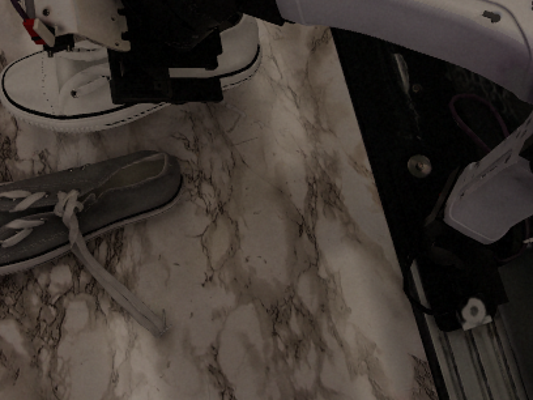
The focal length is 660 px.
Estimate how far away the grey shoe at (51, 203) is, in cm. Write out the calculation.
True size ≈ 8.5 cm
Edges: (45, 175), (63, 255)
Apparent size = sqrt((63 - 45)^2 + (255 - 175)^2) = 82 px
Distance from the camera = focal length * true size / apparent size = 660 * 8.5 / 82 = 68.4 cm
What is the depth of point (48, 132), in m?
0.721
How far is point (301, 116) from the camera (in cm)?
77.9
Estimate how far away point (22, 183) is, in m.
0.661
